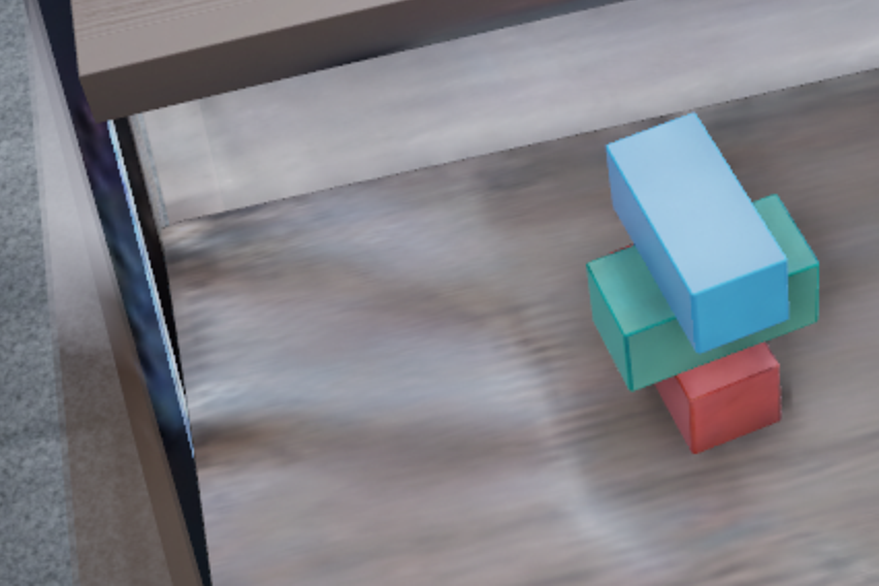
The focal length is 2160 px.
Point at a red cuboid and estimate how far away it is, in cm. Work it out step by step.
Location: (717, 415)
Opposite edges: (674, 418), (779, 378)
Size in pixels = √((779 - 674)² + (418 - 378)²) = 112 px
Actual size ≈ 3.5 cm
Depth = focal length · actual size / size in pixels = 2160 · 3.5 / 112 = 67.5 cm
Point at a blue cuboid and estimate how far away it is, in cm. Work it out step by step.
Location: (665, 170)
Opposite edges: (642, 132), (756, 331)
Size in pixels = √((756 - 642)² + (331 - 132)²) = 229 px
Actual size ≈ 6.6 cm
Depth = focal length · actual size / size in pixels = 2160 · 6.6 / 229 = 62.3 cm
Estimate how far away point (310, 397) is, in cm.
68.2
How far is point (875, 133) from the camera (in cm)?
71.8
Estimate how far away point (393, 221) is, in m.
0.723
